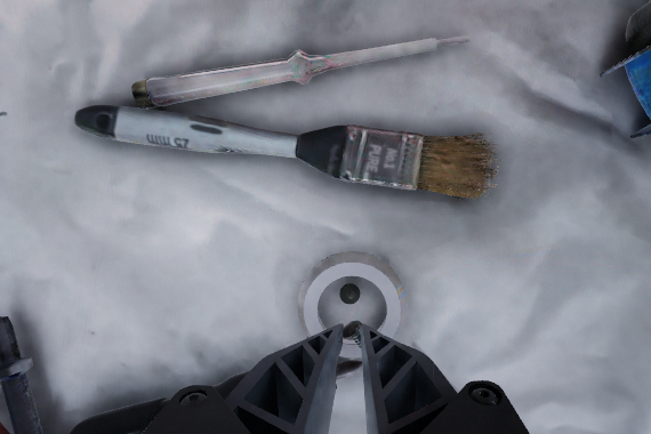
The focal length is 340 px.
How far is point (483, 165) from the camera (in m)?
0.145
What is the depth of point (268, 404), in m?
0.082
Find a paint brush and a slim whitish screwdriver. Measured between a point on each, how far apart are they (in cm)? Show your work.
Paint brush: pixel (392, 162), depth ≈ 14.3 cm
Slim whitish screwdriver: pixel (149, 95), depth ≈ 14.1 cm
Difference across the image ≈ 10.5 cm
Depth difference = 14.3 − 14.1 = 0.2 cm
Straight-line distance = √(difference across the image² + depth difference²) = √(10.5² + 0.2²) = 10.5 cm
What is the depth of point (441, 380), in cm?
7.6
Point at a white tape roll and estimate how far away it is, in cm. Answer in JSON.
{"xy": [369, 270], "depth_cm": 14.5}
